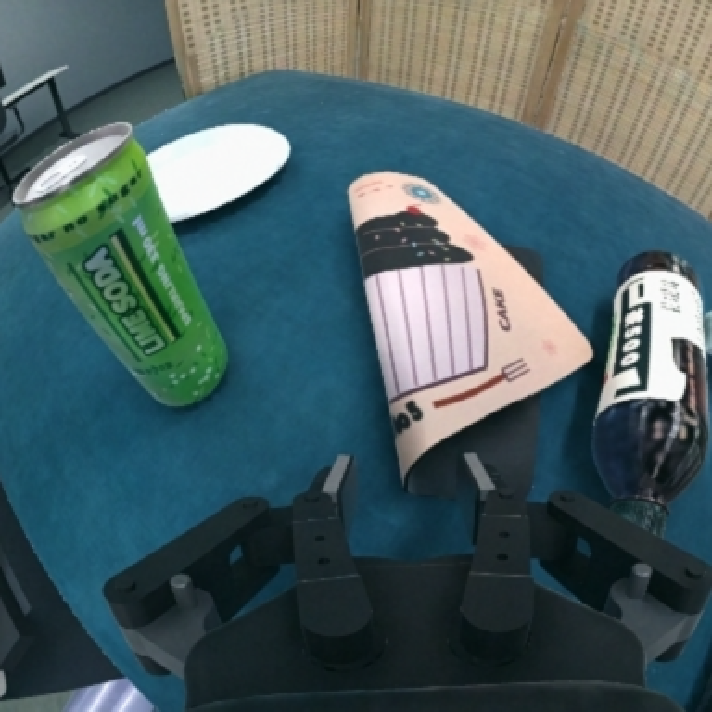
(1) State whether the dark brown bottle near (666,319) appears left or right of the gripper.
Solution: Right
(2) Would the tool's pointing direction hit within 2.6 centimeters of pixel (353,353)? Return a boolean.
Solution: False
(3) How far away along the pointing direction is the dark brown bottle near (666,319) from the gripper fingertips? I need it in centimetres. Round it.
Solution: 4 centimeters
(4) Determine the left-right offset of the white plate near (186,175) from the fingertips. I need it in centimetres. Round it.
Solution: Left 24 centimeters
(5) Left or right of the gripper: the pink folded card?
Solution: Right
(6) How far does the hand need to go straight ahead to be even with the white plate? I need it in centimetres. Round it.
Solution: 21 centimeters
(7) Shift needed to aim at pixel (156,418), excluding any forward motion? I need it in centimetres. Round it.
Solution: Left 15 centimeters and up 1 centimeter
